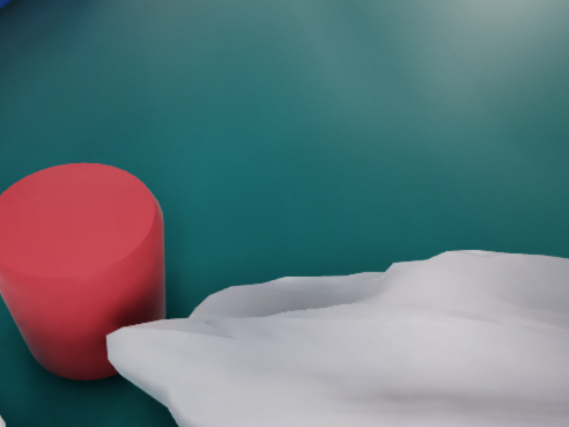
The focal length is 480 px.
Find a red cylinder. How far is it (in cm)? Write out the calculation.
Position in the image: (97, 251)
Edge pixels: (8, 308), (164, 227)
Size in pixels = √((164 − 8)² + (308 − 227)²) = 176 px
Actual size ≈ 4.1 cm
Distance = focal length × actual size / size in pixels = 480 × 4.1 / 176 = 11.2 cm
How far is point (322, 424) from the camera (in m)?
0.085
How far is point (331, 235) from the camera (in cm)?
17.8
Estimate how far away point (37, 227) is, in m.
0.111
